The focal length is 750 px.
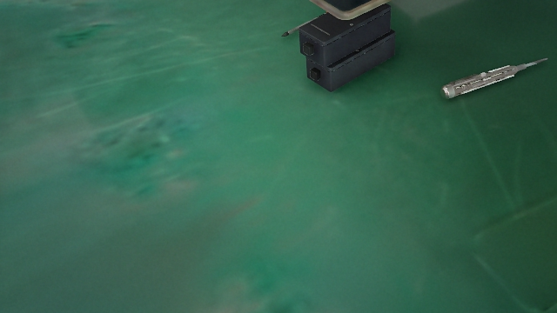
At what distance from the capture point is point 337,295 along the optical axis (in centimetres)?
63.9

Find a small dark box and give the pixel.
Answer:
(352,41)

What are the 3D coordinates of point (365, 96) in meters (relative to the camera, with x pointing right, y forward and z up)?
(0.096, 0.836, 0.066)

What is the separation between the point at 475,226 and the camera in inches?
26.97

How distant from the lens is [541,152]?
75.0 cm

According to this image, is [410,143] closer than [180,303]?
No

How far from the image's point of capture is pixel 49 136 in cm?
82.5

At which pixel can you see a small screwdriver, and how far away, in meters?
(446, 91), 0.812 meters

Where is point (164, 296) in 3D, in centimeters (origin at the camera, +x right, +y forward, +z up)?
(-9.8, 65.1, -12.2)

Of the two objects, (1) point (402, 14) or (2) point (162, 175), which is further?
(1) point (402, 14)

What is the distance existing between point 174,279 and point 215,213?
8.4cm

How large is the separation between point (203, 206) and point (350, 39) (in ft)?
0.831

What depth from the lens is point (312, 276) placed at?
25.84 inches

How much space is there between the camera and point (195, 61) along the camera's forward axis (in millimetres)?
911

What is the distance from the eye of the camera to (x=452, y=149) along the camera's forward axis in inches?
30.01

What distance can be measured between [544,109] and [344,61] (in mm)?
219

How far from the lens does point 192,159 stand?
2.558 ft

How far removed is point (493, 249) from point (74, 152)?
0.438 m

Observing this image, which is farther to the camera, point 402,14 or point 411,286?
point 402,14
